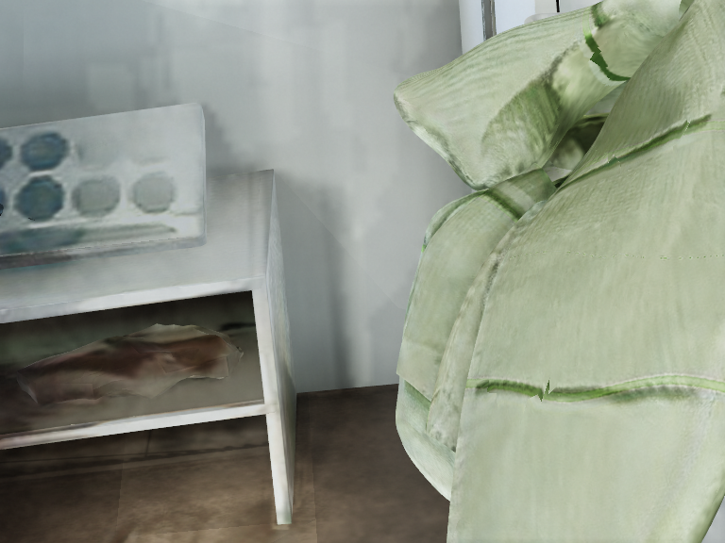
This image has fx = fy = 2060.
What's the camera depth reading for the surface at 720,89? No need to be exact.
about 0.7 m

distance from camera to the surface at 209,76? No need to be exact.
about 2.2 m

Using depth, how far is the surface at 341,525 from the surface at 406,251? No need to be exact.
about 0.4 m

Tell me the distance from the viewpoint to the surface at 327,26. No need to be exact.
about 2.2 m

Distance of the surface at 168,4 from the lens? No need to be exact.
about 2.2 m

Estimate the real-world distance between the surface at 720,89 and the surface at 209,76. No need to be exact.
about 1.6 m

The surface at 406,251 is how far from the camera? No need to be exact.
about 2.3 m

